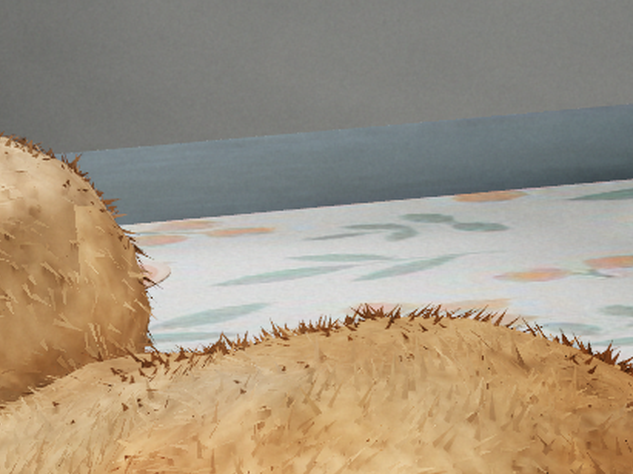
### How far away does point (544, 123) sit from the point where this was shot?
(A) 1.7m (B) 3.2m
A

### How far away does point (627, 285) sit from the point where this was shot?
(A) 1.3m (B) 2.3m (C) 4.1m
A

### How far away does point (404, 431) sit from the point where this was shot?
(A) 1.1m (B) 0.7m
B

### How far away does point (345, 193) sit from the point where this was shot?
(A) 0.7m (B) 0.2m (C) 0.3m (D) 1.5m
D

### How far away does point (581, 182) sit from the point where this was shot?
(A) 1.5m (B) 2.2m (C) 1.1m
A

### How far away does point (425, 265) sit from the point where this was shot?
(A) 1.4m (B) 2.4m
A

